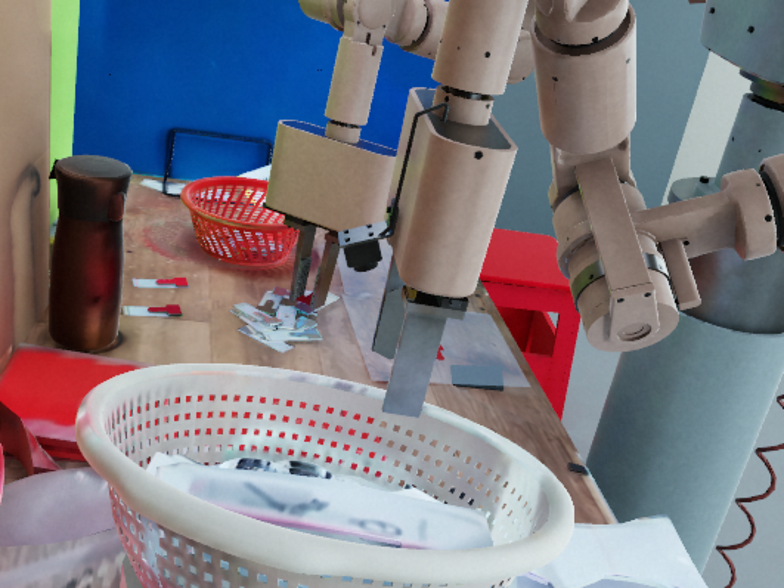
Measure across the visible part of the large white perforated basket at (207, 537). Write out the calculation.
Actual size ≈ 24.7 cm
Opposite edges: (93, 468), (518, 574)
Size in the image = √((518 − 93)² + (574 − 468)²) = 438 px
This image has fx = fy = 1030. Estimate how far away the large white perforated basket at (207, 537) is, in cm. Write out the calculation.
Depth = focal length × actual size / size in the image = 1030 × 24.7 / 438 = 58.1 cm
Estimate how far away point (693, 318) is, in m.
1.120
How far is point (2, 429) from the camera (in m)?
0.854
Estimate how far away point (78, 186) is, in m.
0.958
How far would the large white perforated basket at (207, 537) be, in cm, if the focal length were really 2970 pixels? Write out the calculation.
Depth = focal length × actual size / size in the image = 2970 × 24.7 / 438 = 167.5 cm
